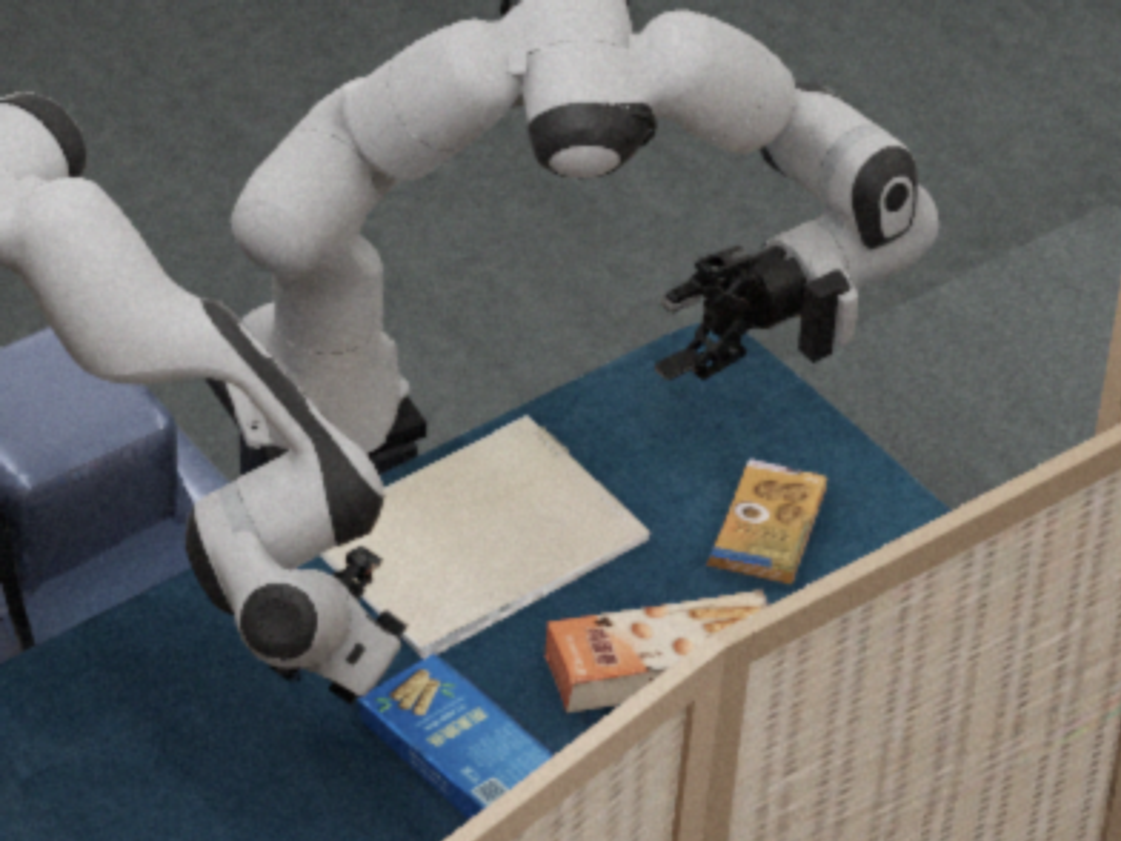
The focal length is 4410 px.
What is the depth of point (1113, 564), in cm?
344.7
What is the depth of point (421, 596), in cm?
447.0
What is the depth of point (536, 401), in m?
4.695
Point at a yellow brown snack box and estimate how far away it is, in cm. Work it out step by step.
Position in the image: (784, 507)
Edge pixels: (729, 507), (808, 536)
Apparent size = √((808 - 729)² + (536 - 507)²) = 84 px
Real size ≈ 8.9 cm
Distance from the camera = focal length · real size / apparent size = 4410 · 8.9 / 84 = 467.2 cm
